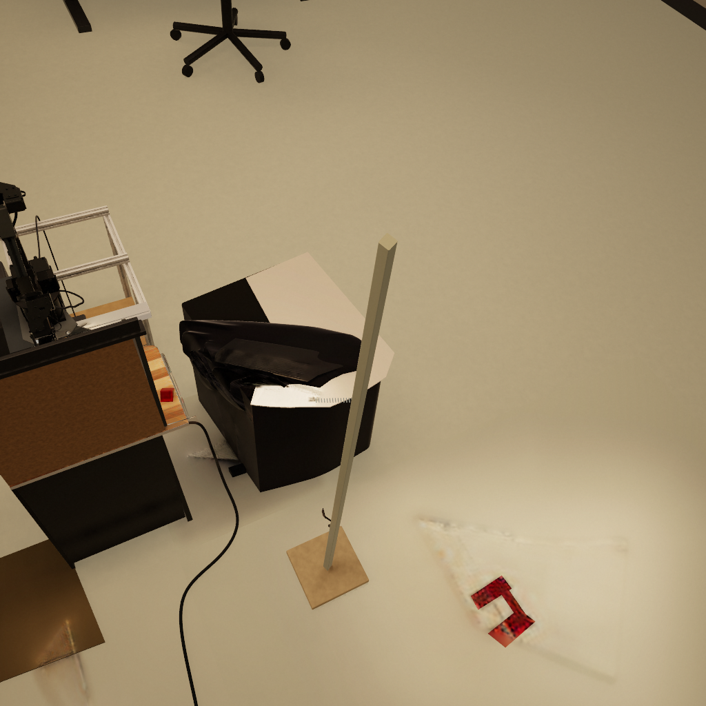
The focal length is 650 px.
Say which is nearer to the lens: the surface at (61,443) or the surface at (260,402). The surface at (61,443).
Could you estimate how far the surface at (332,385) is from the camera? 5.5 ft.
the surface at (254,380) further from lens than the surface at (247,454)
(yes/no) No.
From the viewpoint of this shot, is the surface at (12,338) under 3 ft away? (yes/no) No.
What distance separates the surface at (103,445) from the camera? 4.7 ft.
